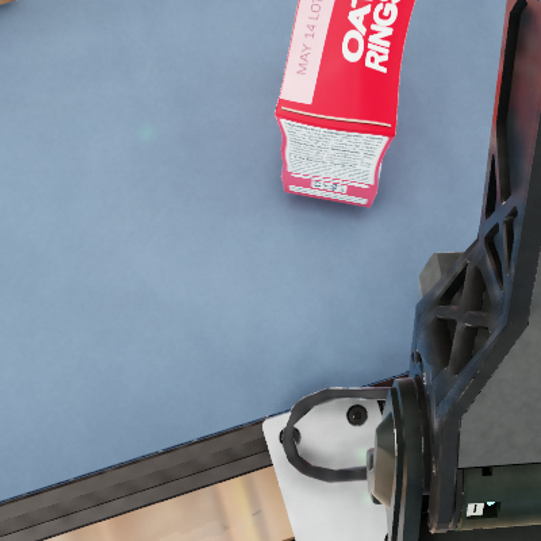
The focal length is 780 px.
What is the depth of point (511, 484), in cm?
21.2
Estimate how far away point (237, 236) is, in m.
0.364
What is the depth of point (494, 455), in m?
0.206
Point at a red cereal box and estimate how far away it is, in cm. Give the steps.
Position in the image: (332, 100)
Edge pixels: (281, 87), (397, 104)
Size in pixels = sqrt((397 - 281)^2 + (104 - 87)^2) = 117 px
Real size: about 3.7 cm
Distance from the camera = focal length * real size / size in pixels = 780 * 3.7 / 117 = 24.7 cm
